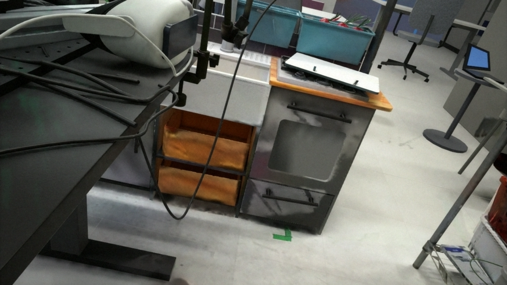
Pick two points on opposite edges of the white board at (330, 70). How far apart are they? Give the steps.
True size ~ 29.7 cm
Edge pixels: (289, 58), (379, 86)
Apparent size = sqrt((379 - 289)**2 + (86 - 58)**2) = 94 px
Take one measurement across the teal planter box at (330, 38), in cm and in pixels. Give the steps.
True size ~ 24.7 cm
Edge pixels: (298, 31), (366, 47)
Apparent size = sqrt((366 - 298)**2 + (47 - 31)**2) = 70 px
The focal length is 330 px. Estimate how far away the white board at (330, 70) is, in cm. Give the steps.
Depth = focal length * true size / apparent size = 330 * 29.7 / 94 = 104.3 cm
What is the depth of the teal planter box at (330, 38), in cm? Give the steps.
Depth = focal length * true size / apparent size = 330 * 24.7 / 70 = 116.4 cm
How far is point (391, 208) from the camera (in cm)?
156.3
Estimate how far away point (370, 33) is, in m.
1.12
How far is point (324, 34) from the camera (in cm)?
113.6
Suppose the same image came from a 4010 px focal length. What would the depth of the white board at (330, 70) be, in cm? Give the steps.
Depth = focal length * true size / apparent size = 4010 * 29.7 / 94 = 1267.0 cm
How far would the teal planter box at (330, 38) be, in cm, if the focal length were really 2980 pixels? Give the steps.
Depth = focal length * true size / apparent size = 2980 * 24.7 / 70 = 1051.5 cm
